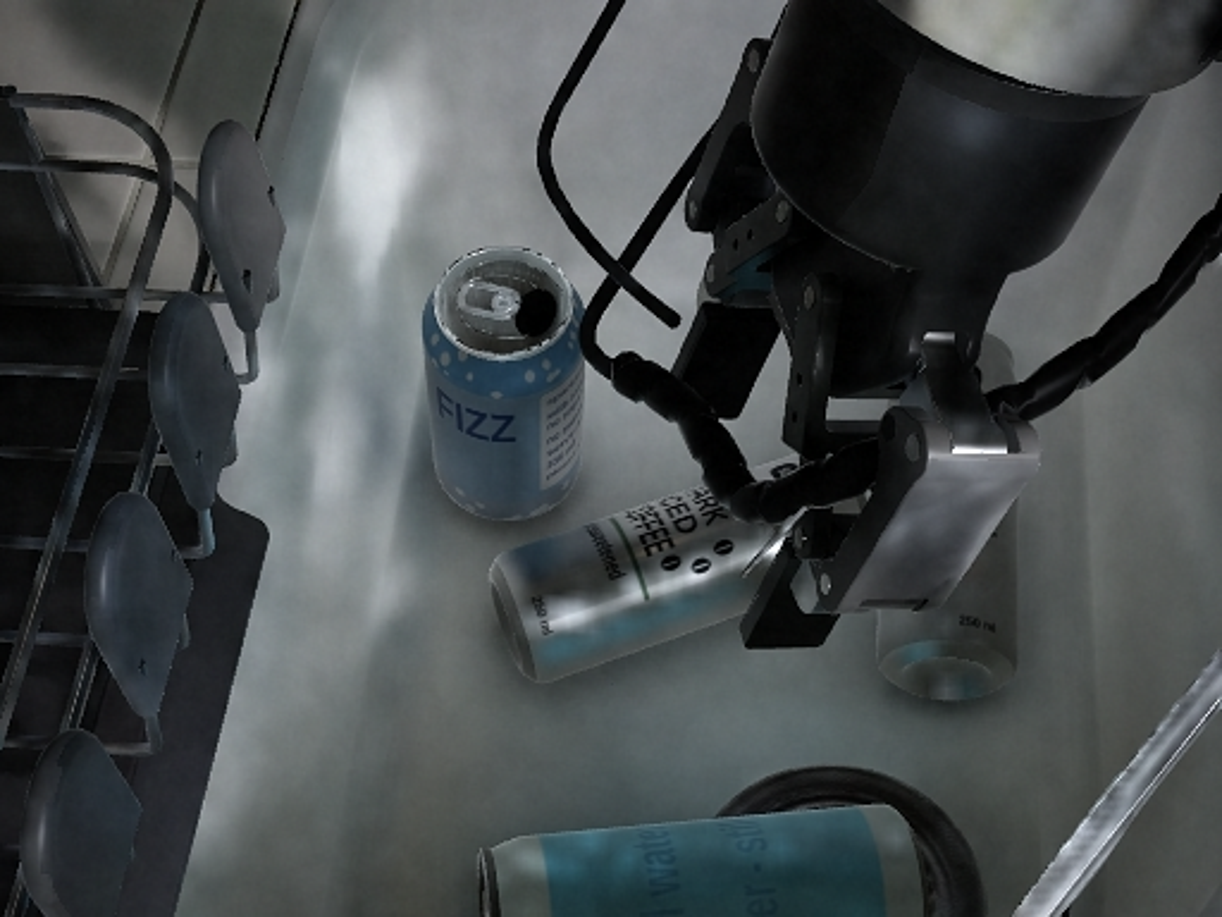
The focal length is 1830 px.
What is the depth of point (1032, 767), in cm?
73.0
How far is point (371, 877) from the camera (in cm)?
71.6
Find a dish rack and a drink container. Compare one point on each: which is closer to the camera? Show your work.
Dish rack: at (139, 579), depth ≈ 43.3 cm
Drink container: at (531, 395), depth ≈ 71.8 cm
Depths: 43.3 < 71.8
Closer to the camera: dish rack
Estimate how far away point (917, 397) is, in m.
0.38
